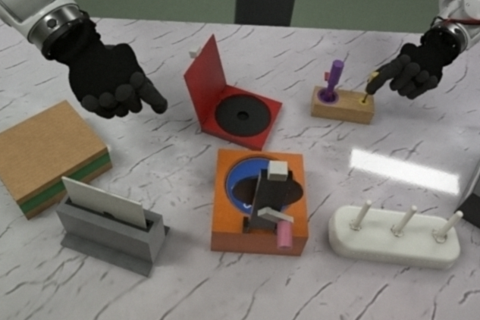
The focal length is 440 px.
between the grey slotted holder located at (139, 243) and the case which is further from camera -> case
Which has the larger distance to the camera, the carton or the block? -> block
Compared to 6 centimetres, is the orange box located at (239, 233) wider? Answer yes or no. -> Yes
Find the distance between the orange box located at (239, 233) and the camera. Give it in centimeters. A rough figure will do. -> 70
